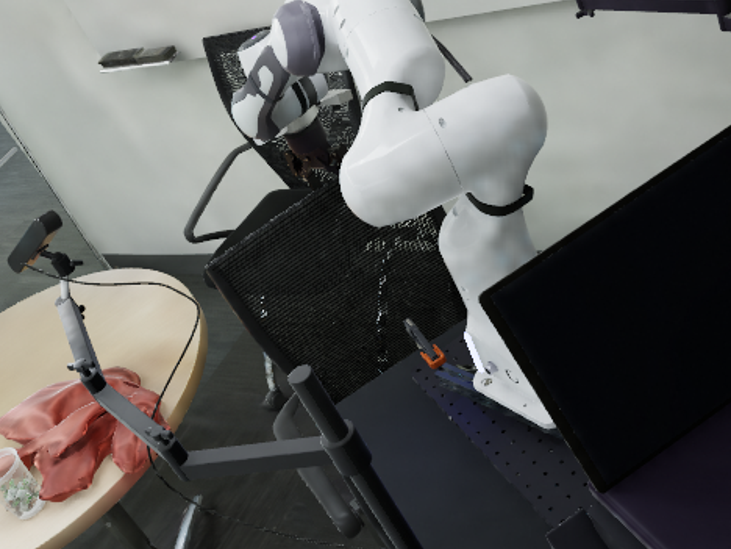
Depth to the point at (246, 490), please. (in cm) Format: JSON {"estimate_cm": 298}
What distance separates the point at (627, 488) from the cup at (5, 487) (cm)? Format: JSON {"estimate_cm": 131}
What's the distance to the point at (228, 545) from the camera position (cm)? Format: JSON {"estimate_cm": 285}
Pick the nearer of the point at (330, 150) and the point at (394, 38). Format: JSON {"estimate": "point at (394, 38)"}
What's the depth of the cup at (5, 487) in this frame (cm)? Format: JSON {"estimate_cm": 198}
